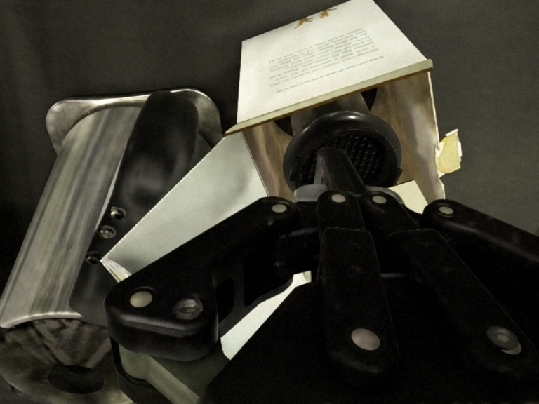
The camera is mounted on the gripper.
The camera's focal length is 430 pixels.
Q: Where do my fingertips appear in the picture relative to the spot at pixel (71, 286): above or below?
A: above
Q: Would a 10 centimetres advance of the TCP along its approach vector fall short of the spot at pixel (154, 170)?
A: nope
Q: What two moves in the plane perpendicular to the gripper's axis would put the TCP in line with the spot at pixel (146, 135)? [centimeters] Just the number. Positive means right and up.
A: -8.8, -1.4
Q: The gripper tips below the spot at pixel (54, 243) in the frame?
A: nope
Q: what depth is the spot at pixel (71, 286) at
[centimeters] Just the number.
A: 25.4
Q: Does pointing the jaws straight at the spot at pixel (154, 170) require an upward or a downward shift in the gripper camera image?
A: down
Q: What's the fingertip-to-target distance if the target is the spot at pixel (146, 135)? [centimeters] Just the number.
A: 11.8
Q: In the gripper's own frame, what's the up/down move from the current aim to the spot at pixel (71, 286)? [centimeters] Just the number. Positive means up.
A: -9.5
